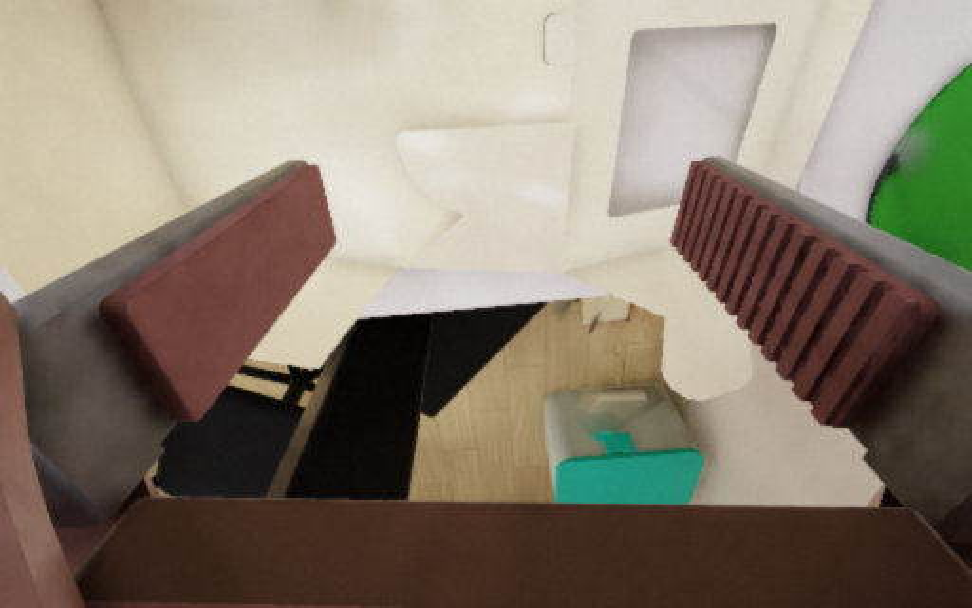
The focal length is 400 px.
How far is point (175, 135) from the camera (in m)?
0.200
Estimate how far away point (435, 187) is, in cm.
17.5
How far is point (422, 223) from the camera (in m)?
0.201
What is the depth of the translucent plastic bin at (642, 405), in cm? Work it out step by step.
True span ≈ 46.7 cm
Edges: (546, 446), (671, 404)
Apparent span = √((671 − 546)² + (446 − 404)²) = 132 px
Depth = focal length × true span / apparent span = 400 × 46.7 / 132 = 141.5 cm
